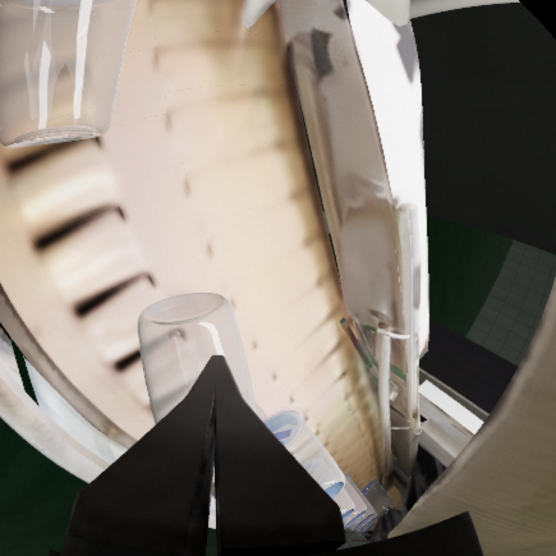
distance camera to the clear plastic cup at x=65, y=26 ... 51 mm
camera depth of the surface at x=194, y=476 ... 40 mm
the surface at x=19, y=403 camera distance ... 79 mm
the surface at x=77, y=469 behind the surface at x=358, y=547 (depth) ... 70 mm
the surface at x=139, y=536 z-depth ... 25 mm
